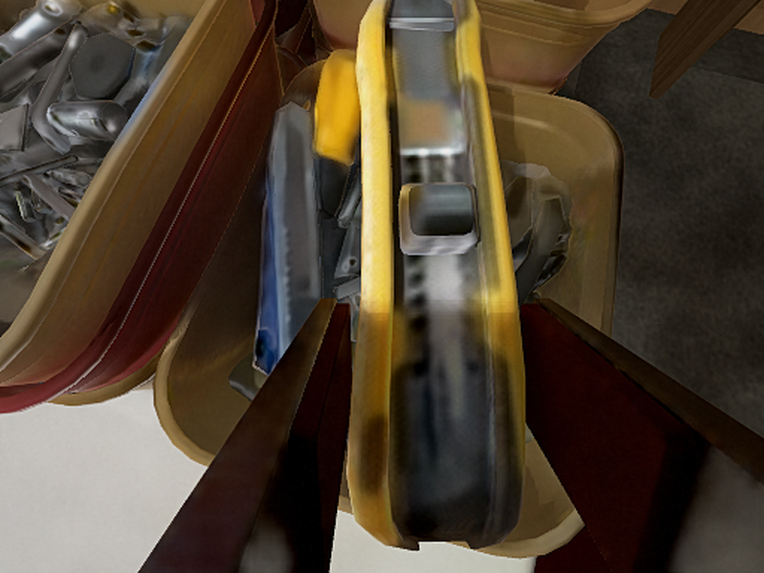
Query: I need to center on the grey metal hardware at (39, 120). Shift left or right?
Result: Left.
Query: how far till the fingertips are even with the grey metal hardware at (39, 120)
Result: 10.3 centimetres.
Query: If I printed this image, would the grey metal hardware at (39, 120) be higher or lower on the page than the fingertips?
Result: Higher.
